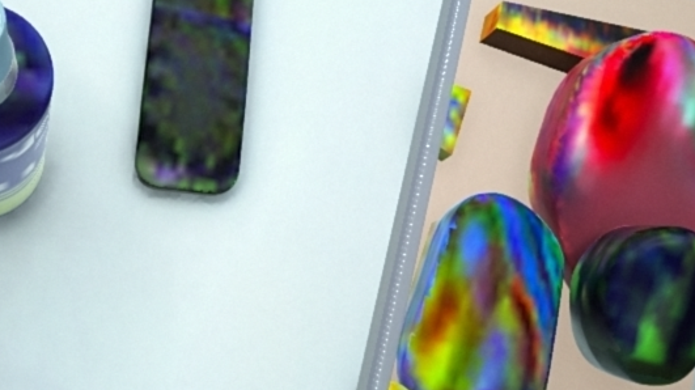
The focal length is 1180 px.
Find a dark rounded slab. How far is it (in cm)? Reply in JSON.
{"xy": [200, 37], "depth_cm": 53.4}
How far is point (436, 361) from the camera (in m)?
0.477
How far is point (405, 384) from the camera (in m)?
0.481
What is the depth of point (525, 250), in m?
0.488
